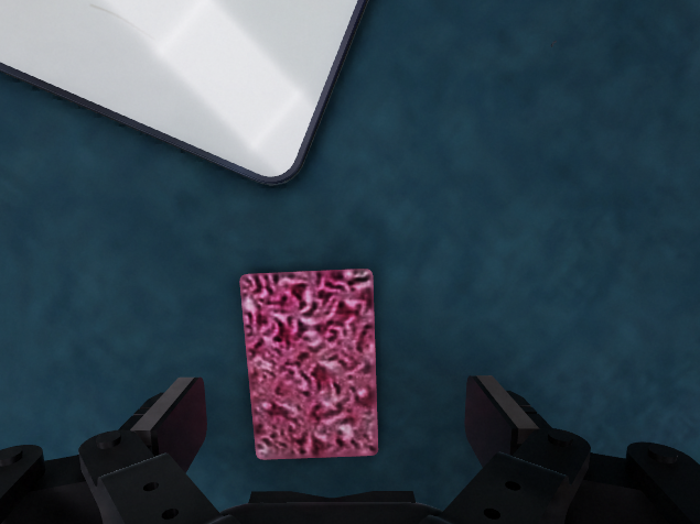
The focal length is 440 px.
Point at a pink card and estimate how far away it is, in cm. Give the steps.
Position in the image: (319, 339)
Endpoints: (305, 270), (314, 457)
Apparent size = sqrt((314 - 305)^2 + (457 - 270)^2) = 187 px
True size ≈ 8.7 cm
Distance = focal length * true size / apparent size = 440 * 8.7 / 187 = 20.5 cm
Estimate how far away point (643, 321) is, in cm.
19.3
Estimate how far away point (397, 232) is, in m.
0.186
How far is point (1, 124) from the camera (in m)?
0.179
